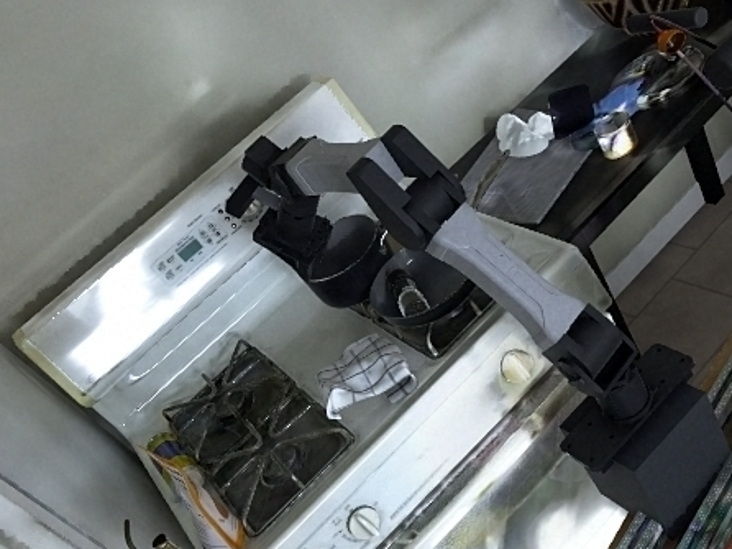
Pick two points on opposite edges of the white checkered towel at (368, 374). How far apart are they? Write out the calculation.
Physical size ≈ 14.2 cm
Edge pixels: (321, 395), (405, 358)
Size in the image = √((405 - 321)² + (395 - 358)²) = 92 px
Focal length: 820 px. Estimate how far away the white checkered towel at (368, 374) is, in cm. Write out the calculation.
Distance from the camera = focal length × physical size / size in the image = 820 × 14.2 / 92 = 126.6 cm
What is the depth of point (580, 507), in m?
1.535
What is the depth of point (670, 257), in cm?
260.0
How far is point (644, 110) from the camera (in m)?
1.842
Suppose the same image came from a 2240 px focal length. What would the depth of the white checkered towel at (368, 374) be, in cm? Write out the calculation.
Distance from the camera = focal length × physical size / size in the image = 2240 × 14.2 / 92 = 345.7 cm
